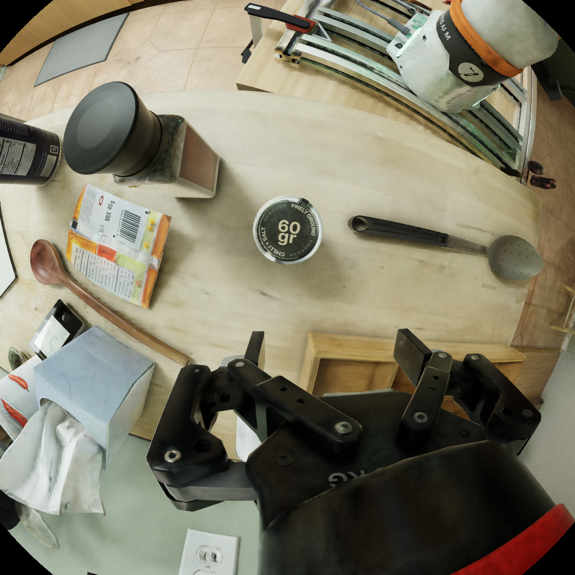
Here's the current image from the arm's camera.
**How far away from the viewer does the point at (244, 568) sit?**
17.3 cm

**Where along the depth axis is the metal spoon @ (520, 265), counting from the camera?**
26.5 cm

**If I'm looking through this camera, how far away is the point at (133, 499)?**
22.9 cm

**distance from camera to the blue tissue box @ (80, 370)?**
21.1 cm

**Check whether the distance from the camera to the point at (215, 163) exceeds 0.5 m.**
No

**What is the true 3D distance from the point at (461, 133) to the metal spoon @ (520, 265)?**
22.7 cm

